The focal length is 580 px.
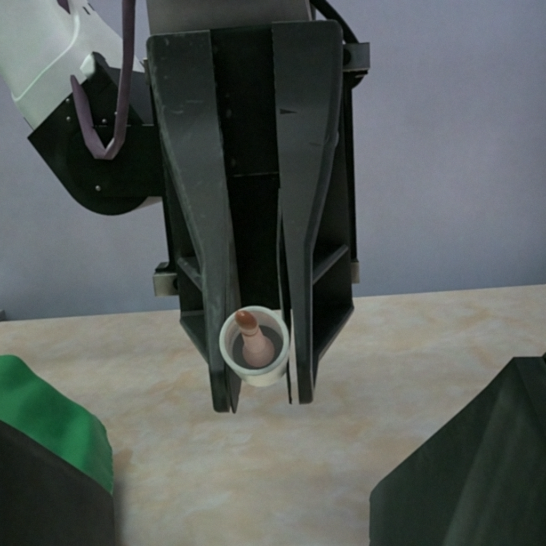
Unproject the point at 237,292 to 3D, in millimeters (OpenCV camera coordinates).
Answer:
(-12, 6, 189)

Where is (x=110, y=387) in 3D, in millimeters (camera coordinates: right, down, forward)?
(-134, 94, 480)

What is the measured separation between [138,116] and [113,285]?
0.49m

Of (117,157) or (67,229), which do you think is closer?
(117,157)

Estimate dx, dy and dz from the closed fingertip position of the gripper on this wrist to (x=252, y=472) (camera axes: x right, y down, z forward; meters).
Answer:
(-0.007, 0.084, 0.252)

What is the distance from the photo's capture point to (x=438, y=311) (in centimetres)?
60.5

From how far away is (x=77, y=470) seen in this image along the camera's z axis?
78 millimetres

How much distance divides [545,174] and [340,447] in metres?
0.51

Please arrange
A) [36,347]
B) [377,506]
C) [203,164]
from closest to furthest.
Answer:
[377,506]
[203,164]
[36,347]

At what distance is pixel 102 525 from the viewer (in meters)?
0.09

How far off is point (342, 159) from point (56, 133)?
168mm

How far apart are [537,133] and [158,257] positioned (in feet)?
1.60

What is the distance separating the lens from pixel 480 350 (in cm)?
49.8

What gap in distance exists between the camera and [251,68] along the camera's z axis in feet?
0.66

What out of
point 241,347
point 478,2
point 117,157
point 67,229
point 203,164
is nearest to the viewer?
point 241,347

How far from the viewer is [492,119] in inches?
27.60

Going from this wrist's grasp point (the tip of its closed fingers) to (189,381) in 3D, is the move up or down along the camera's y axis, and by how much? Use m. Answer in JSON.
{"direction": "down", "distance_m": 0.056}

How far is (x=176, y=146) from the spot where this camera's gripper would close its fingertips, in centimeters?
11.9

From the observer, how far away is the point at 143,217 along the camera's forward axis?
0.73 meters

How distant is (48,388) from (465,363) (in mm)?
318

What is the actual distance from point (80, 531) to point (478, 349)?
1.537 ft

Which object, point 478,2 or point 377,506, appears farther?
point 478,2

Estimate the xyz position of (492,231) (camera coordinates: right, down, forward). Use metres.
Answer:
(0.276, -0.052, 0.733)

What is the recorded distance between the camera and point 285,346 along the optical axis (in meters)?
0.13

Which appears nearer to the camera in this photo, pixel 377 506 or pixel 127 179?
pixel 377 506

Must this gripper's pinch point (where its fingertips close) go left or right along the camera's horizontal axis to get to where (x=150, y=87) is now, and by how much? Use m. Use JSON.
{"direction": "left", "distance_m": 0.040}

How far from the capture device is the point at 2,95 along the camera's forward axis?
2.271ft
